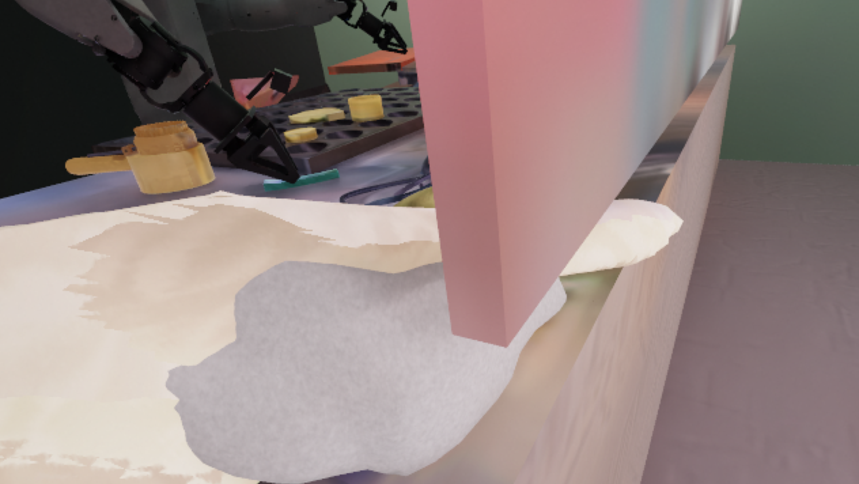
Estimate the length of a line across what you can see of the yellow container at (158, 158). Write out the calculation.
Physical span ≈ 20.8 cm
Opposite edges: (77, 174), (205, 149)
Apparent span = √((205 − 77)² + (174 − 149)²) = 130 px
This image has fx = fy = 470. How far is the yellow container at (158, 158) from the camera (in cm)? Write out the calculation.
Depth = focal length × physical span / apparent span = 470 × 20.8 / 130 = 75.2 cm
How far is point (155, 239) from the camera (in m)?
0.226
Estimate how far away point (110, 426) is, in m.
0.208
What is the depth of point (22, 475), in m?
0.194
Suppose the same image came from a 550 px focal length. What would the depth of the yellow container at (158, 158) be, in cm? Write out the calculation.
Depth = focal length × physical span / apparent span = 550 × 20.8 / 130 = 88.0 cm
